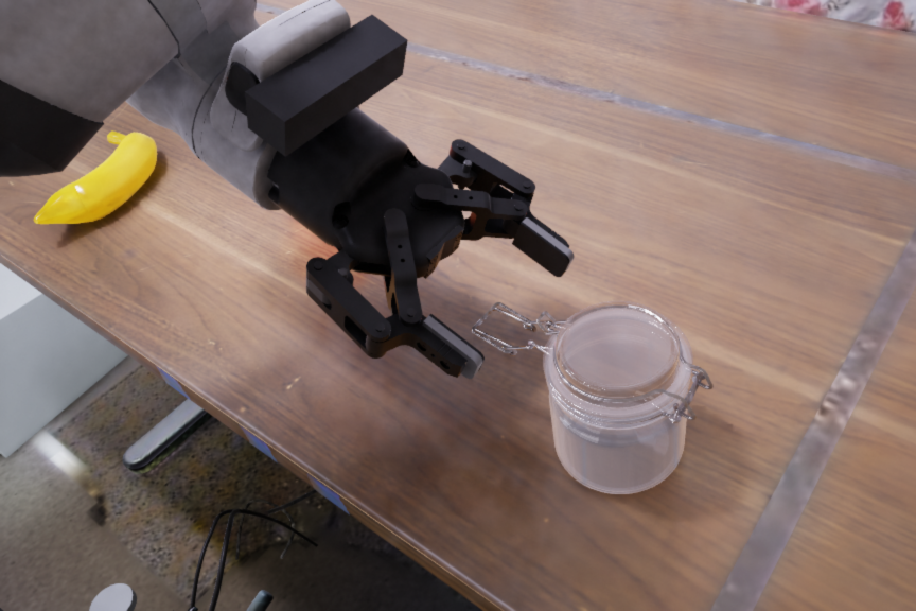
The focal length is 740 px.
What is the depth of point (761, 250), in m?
0.572
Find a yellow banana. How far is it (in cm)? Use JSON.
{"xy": [129, 161], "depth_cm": 68.9}
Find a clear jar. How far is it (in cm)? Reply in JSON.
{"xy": [617, 433], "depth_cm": 38.9}
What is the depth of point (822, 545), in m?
0.399
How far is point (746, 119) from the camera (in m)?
0.706
